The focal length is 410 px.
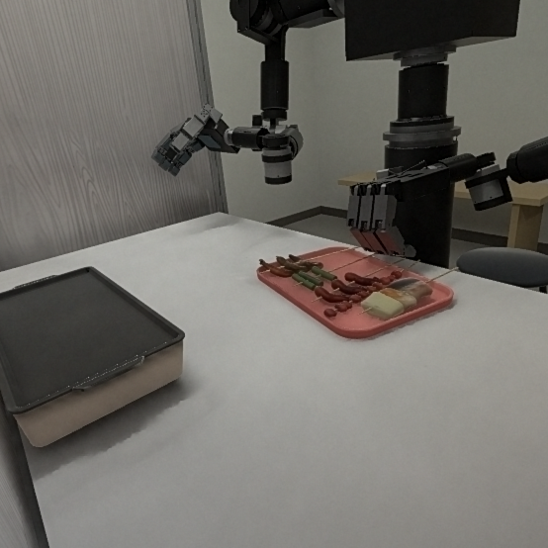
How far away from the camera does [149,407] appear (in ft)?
1.524

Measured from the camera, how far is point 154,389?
47.4 centimetres

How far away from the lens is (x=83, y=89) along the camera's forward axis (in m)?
1.016

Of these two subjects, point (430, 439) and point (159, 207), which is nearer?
point (430, 439)

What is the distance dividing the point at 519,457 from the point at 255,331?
0.343m

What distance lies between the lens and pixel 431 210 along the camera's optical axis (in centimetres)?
91.9

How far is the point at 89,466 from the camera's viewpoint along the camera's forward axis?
0.392 m

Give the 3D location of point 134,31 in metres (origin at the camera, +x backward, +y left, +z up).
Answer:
(-1.058, 0.375, 0.648)

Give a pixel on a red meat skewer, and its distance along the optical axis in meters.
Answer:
(347,306), 0.626 meters

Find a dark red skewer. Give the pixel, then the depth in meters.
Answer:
[352, 276], 0.697 meters

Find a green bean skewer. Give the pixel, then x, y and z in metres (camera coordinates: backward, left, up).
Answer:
(312, 281), at (-0.715, -0.065, -0.013)

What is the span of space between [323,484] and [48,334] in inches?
15.22

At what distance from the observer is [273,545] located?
1.018ft

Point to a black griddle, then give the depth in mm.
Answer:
(49, 329), 531 mm

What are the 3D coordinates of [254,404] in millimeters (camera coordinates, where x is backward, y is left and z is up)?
(-456, 22, -145)

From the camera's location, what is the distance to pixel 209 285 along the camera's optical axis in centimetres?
77.1

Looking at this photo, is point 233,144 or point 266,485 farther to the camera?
point 233,144

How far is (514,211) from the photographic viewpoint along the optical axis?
2291mm

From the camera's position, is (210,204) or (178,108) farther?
(210,204)

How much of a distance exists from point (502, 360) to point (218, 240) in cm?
69.9

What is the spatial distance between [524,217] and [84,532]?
260.1cm

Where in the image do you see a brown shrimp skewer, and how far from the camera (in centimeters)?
(288, 266), 77.5 centimeters
